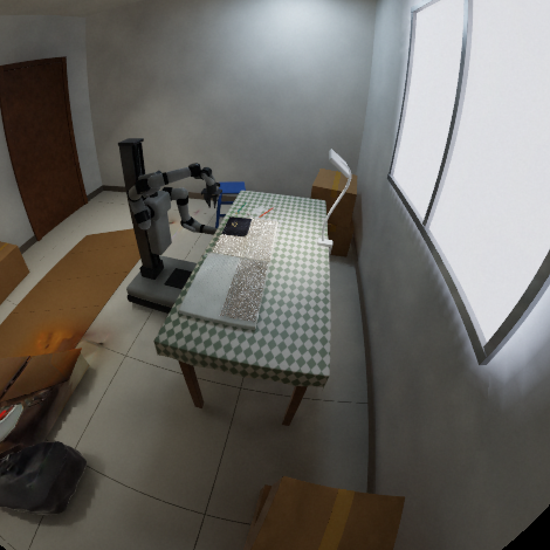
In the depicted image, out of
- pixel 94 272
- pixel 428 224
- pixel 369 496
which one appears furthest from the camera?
pixel 94 272

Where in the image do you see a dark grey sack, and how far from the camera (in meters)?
[40, 463], 0.766 meters

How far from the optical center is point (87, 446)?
110.3cm

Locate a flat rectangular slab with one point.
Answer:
[228, 301]

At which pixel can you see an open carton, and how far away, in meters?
(34, 424), 0.961 meters

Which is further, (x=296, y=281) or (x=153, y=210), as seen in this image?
(x=153, y=210)

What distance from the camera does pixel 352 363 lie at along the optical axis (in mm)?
1774

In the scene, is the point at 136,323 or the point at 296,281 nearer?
the point at 296,281

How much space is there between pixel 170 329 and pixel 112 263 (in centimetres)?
173.2

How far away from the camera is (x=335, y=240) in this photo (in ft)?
8.458

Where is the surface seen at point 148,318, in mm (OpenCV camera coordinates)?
(-936, 350, 1894)

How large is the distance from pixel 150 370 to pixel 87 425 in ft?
1.854

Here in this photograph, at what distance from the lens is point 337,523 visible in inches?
22.01

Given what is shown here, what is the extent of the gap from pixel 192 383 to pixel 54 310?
152.8 centimetres

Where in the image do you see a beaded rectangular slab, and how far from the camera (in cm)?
(263,247), 143.0 cm

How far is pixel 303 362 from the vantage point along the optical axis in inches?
37.80

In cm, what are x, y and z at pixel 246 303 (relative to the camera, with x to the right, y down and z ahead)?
(-11.6, 11.8, 112.4)

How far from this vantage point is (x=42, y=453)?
2.653 ft

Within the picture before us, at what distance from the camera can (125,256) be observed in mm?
2391

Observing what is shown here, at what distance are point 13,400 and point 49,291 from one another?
1.200m

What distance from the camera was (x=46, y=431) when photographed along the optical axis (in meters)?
1.048
